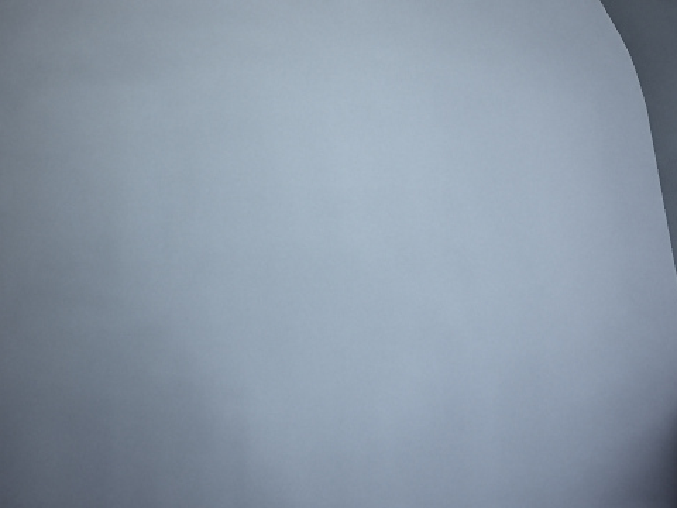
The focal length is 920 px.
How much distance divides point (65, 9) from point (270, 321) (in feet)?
0.108

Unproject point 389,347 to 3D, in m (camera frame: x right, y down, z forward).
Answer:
(0.003, 0.006, 0.062)

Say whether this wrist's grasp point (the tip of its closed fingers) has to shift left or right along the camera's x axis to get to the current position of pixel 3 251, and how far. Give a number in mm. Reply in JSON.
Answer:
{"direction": "left", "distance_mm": 21}

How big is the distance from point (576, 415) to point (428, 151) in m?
0.021

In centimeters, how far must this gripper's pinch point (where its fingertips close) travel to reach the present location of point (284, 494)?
2.2

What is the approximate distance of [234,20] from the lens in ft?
0.232

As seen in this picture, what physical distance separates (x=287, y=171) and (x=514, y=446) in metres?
0.025

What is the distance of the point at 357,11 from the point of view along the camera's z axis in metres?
0.072

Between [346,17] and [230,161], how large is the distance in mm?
15

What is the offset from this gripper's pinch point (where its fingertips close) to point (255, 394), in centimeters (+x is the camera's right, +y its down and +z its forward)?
(-0.2, -0.3, -2.0)

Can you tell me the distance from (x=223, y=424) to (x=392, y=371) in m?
0.012

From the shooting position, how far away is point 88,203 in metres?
0.066

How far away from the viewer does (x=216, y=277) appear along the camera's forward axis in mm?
63

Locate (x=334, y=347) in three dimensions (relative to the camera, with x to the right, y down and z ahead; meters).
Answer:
(0.000, 0.006, 0.061)

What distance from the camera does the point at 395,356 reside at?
6.2 cm

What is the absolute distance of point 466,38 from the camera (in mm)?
72

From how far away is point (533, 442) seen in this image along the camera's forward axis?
6.3 cm

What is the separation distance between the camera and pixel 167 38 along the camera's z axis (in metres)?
0.070

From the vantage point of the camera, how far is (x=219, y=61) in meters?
0.069

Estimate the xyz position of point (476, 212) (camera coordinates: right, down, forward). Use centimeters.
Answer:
(1.0, -0.3, 6.6)
